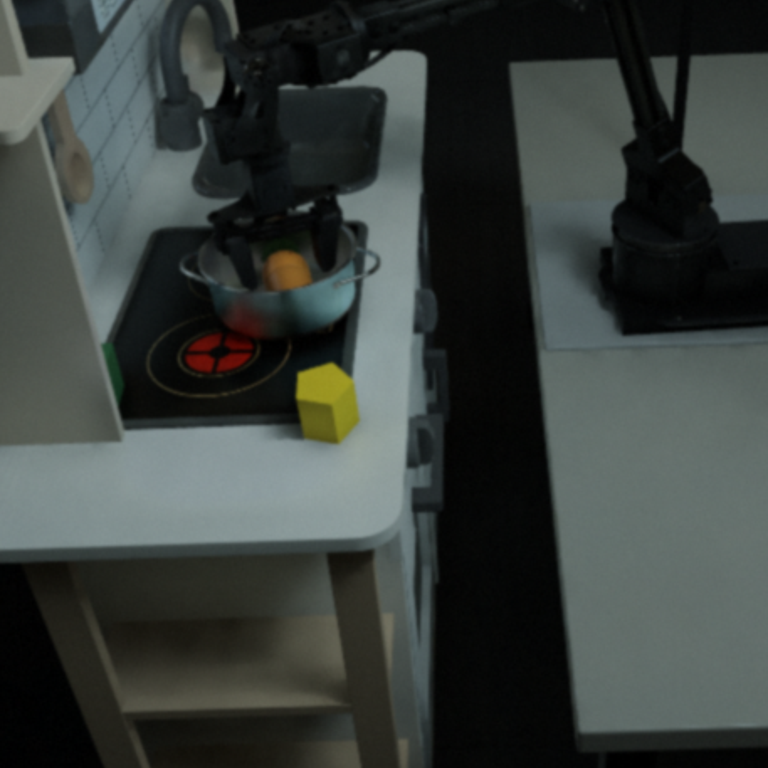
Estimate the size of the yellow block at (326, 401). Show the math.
Actual span: about 5.3 cm
Edges: (321, 366), (333, 443)
Span in pixels = sqrt((333 - 321)^2 + (443 - 366)^2) = 78 px
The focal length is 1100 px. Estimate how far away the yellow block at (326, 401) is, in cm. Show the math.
Depth = focal length * actual span / span in pixels = 1100 * 5.3 / 78 = 74.7 cm
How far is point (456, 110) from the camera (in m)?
2.504
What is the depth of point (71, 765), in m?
1.185
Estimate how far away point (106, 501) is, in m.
0.716
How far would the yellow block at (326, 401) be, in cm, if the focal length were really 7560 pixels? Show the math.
Depth = focal length * actual span / span in pixels = 7560 * 5.3 / 78 = 513.7 cm
